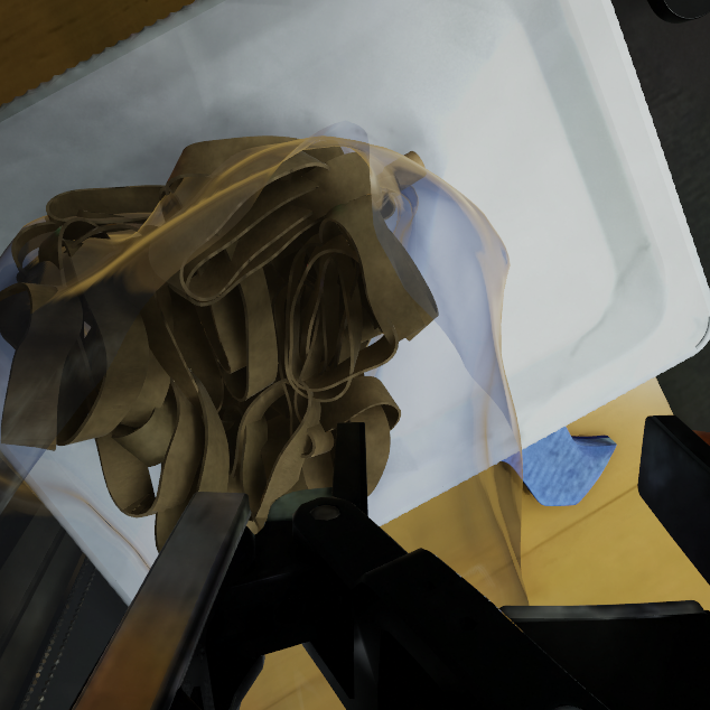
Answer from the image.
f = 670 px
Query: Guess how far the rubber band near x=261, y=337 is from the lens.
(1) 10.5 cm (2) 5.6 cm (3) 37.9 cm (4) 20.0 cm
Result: (4) 20.0 cm
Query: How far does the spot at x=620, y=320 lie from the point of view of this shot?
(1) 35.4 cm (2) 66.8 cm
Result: (1) 35.4 cm
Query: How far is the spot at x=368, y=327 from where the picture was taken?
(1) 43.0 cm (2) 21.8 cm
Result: (2) 21.8 cm
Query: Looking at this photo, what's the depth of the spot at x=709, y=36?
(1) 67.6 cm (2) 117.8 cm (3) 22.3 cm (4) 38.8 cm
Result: (2) 117.8 cm
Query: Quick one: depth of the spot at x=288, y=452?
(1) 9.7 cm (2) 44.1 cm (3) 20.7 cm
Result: (3) 20.7 cm
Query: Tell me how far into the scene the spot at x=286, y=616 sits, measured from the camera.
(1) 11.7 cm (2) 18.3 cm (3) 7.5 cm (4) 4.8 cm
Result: (1) 11.7 cm
